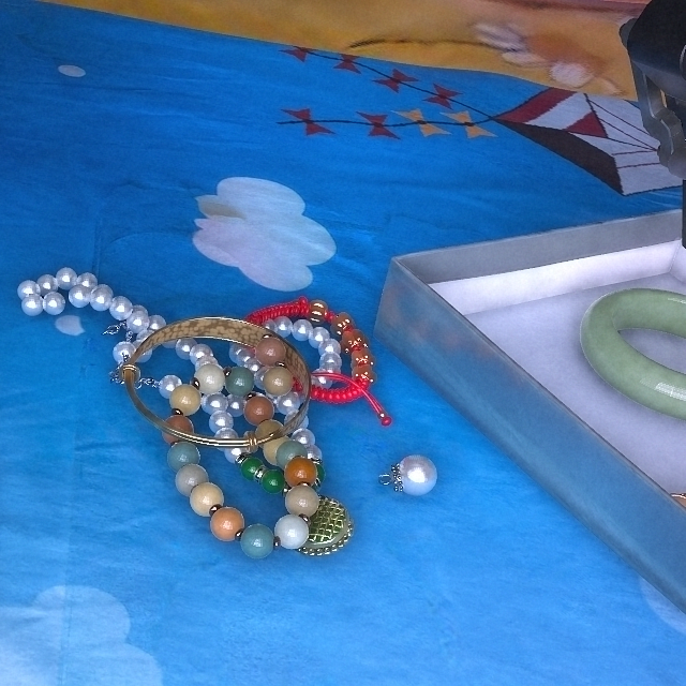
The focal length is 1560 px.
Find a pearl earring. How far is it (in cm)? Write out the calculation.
Location: (422, 478)
Edges: (391, 469), (436, 479)
Span in the image = √((436 - 391)² + (479 - 469)²) = 46 px
Real span ≈ 1.5 cm
Depth = focal length · real span / span in the image = 1560 · 1.5 / 46 = 50.9 cm
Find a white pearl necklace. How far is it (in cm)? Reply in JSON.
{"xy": [66, 280], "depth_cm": 56.7}
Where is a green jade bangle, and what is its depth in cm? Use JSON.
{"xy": [666, 383], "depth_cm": 58.4}
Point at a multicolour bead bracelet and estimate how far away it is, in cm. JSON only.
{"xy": [262, 547], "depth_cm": 46.6}
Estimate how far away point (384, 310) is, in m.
0.59
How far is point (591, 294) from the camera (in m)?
0.67
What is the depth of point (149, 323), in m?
0.56
